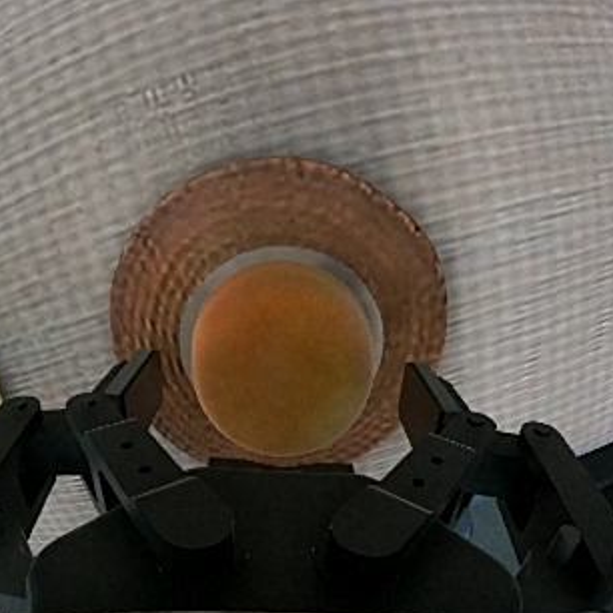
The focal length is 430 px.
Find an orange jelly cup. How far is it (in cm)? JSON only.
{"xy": [289, 387], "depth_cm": 14.3}
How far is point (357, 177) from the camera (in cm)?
16.8
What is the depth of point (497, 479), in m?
0.097
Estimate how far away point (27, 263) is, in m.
0.186
